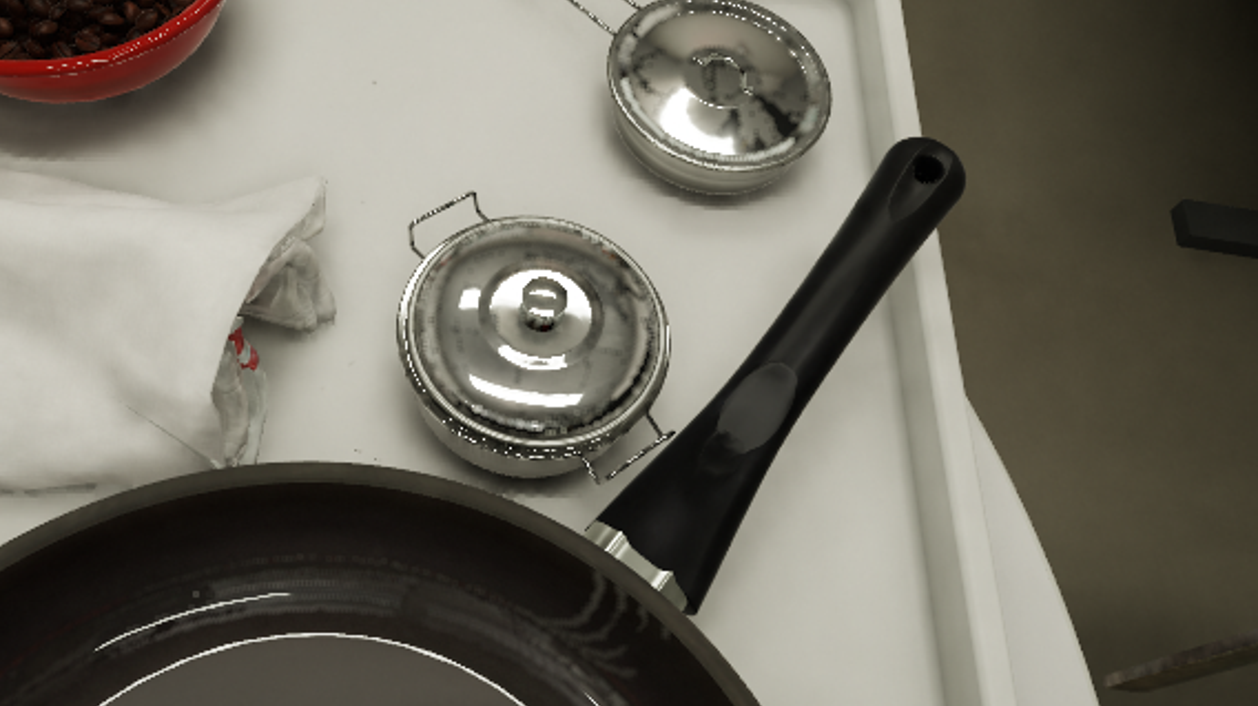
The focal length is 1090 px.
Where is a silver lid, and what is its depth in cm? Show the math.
Pixel: (572, 324)
Endpoints: (405, 331), (666, 331)
Span in pixels = 666 − 405 = 261 px
True span ≈ 9.5 cm
Distance = focal length × true span ÷ span in pixels = 1090 × 9.5 ÷ 261 = 39.7 cm
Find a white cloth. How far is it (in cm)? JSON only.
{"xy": [80, 299], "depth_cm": 36.5}
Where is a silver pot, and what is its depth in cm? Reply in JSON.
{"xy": [517, 461], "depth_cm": 38.6}
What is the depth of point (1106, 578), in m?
1.213
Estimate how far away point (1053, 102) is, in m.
1.540
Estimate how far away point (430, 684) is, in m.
0.363
